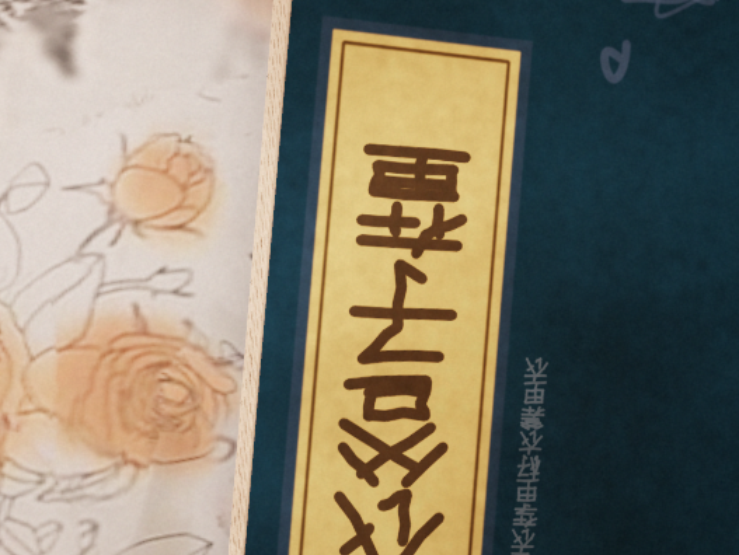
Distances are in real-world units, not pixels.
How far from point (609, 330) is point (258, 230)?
2.4 inches.

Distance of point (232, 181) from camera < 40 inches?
Yes.

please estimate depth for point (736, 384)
15.9 inches.

